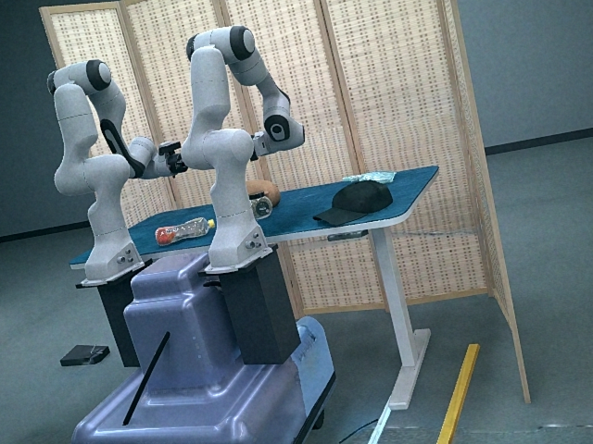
Camera-to-plastic bottle seen at (185,228) range?
(a) 1.16 meters (b) 2.45 meters
(b) 2.45 meters
Give me the direct distance from the point at (117,283) to the flat black box seen at (81,354).
(a) 0.54 meters (b) 0.95 meters (c) 1.69 meters (d) 3.01 meters
(c) 1.69 meters
Which one's nearer, the black baseball cap seen at (346,200) or the flat black box seen at (81,354)?
(a) the flat black box (b) the black baseball cap
(b) the black baseball cap
What's the distance from my viewpoint to the point at (235,28)?
(a) 1.94 meters (b) 3.46 meters
(a) 1.94 meters
please estimate depth for the point at (117,283)
(a) 2.11 meters (b) 4.41 meters (c) 0.48 meters (d) 1.01 meters
(a) 2.11 meters
What's the z-distance of the point at (187,74) from the camera?
(a) 5.20 meters (b) 3.20 meters
(b) 3.20 meters
